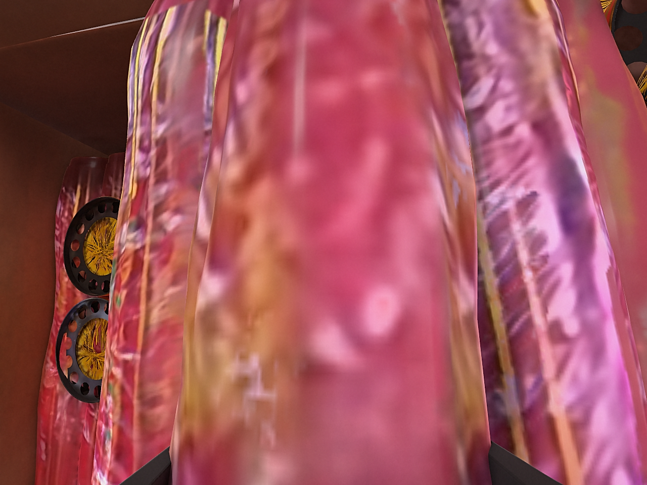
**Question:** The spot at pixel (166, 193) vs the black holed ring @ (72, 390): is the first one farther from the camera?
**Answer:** Nope

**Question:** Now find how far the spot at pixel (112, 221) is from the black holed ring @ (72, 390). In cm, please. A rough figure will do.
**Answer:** Approx. 29 cm

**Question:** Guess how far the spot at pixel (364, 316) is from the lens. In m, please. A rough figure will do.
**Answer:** Approx. 0.07 m

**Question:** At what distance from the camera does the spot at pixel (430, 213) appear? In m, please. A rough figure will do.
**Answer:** Approx. 0.08 m

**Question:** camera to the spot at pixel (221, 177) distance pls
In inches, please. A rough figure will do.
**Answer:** Approx. 3 in

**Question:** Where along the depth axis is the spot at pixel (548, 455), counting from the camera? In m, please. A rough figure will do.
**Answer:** Approx. 0.14 m

